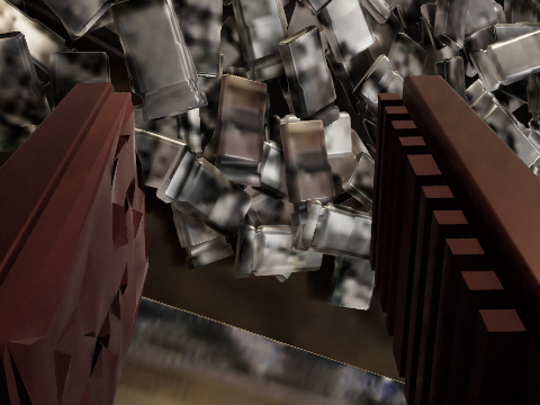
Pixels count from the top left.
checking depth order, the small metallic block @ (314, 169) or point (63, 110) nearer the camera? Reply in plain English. Point (63, 110) is closer.
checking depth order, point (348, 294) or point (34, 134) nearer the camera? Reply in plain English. Point (34, 134) is closer.
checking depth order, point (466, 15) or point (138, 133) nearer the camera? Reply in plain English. Point (138, 133) is closer.
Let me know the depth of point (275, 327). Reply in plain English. Its depth is about 13.3 centimetres.
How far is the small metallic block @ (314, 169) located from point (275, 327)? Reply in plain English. Just about 3.1 centimetres.
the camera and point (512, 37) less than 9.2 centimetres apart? no
